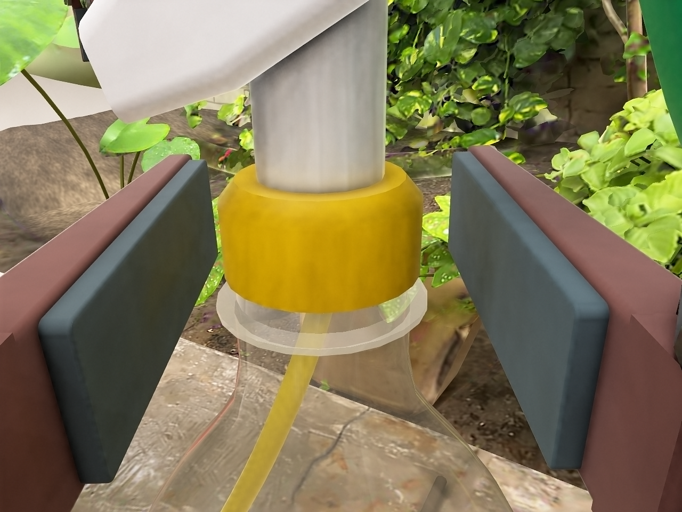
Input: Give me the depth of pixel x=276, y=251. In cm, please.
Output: Looks like 6.9 centimetres.
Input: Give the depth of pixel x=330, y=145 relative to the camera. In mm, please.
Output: 69 millimetres, roughly.
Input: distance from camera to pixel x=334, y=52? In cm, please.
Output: Depth: 6.5 centimetres.
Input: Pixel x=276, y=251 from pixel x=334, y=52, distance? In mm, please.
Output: Roughly 24 millimetres.
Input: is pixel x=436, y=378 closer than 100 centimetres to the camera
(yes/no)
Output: yes
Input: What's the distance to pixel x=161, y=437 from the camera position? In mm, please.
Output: It's roughly 561 millimetres from the lens.
